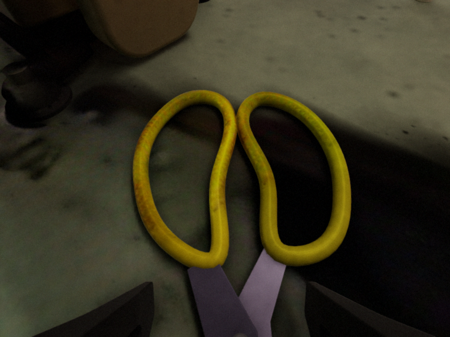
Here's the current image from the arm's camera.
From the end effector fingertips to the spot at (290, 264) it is 3.2 cm.
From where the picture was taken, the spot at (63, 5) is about 17.3 cm away.
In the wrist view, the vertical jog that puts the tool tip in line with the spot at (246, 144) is 5.3 cm up.
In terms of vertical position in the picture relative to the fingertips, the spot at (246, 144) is further up.
